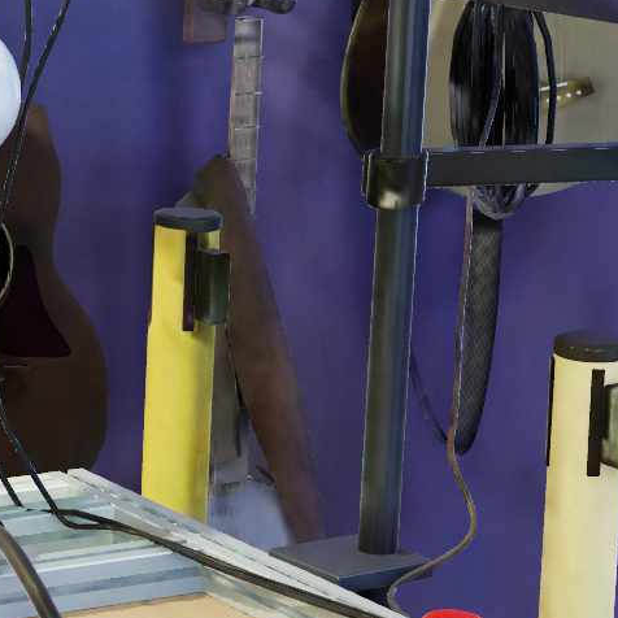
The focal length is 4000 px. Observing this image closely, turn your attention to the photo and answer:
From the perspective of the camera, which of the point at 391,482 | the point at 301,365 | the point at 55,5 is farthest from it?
the point at 301,365

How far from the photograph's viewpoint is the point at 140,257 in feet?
14.83

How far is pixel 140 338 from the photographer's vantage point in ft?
14.91

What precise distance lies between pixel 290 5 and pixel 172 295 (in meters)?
0.79

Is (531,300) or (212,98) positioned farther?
(531,300)

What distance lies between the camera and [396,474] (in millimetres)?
3111

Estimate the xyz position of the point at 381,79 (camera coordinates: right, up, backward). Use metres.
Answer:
(0.081, 0.256, -4.478)

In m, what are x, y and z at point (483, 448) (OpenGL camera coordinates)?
(0.215, -0.172, -4.915)

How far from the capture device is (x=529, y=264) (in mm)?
4896

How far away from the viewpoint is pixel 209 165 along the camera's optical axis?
4429 millimetres

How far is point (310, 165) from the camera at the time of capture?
15.244ft

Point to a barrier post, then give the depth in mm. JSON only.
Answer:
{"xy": [584, 508], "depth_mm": 3272}

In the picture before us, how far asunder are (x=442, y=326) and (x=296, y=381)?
1.242ft

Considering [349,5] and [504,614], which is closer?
[349,5]

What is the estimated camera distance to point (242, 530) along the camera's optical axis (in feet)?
14.93

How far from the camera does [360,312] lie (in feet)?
15.56

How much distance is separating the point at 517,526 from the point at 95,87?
2.961 ft

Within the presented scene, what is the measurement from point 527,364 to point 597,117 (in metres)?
0.41
